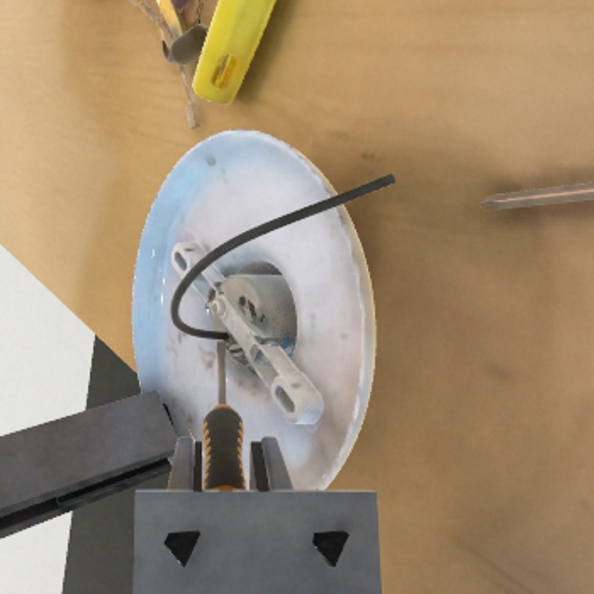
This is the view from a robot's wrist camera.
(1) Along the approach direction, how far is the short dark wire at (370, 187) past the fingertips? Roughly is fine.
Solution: 3 cm.
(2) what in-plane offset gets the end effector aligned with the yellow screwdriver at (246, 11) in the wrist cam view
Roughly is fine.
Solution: Right: 1 cm; up: 15 cm.
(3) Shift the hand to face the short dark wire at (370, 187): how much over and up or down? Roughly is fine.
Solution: Right: 4 cm; up: 8 cm.
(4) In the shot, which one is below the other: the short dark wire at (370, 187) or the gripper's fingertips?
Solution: The gripper's fingertips.
